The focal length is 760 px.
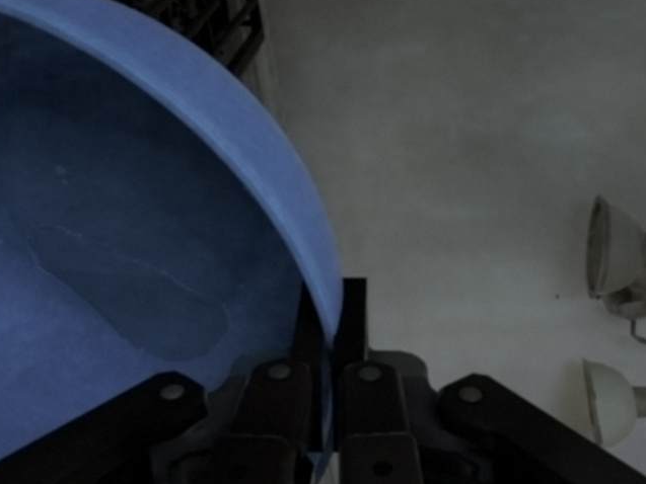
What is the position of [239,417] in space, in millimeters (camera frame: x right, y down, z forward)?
(-14, 29, 133)

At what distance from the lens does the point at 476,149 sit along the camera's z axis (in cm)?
142.6

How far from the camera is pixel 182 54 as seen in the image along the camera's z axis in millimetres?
158

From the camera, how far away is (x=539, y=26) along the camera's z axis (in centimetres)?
129.7

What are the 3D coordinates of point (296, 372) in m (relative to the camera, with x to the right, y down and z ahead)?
(-0.005, 0.024, 0.144)

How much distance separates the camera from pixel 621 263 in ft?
4.21

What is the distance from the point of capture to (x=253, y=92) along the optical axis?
138.2 cm

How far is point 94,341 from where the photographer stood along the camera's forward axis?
0.27 metres

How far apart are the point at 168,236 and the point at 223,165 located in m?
0.03

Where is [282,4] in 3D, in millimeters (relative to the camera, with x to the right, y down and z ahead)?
(-70, -419, 1322)

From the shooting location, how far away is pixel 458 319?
5.335 ft

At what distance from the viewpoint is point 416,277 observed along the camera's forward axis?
5.194ft

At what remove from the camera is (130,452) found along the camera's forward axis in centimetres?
13.1
